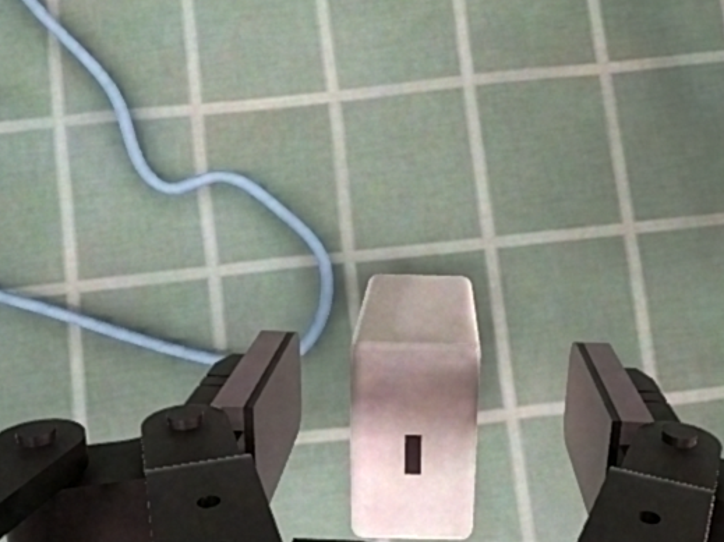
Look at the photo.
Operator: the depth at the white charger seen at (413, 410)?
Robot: 15.3 cm
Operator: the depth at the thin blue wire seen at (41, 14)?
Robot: 23.5 cm
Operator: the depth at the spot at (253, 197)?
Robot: 22.5 cm
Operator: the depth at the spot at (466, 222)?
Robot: 21.9 cm
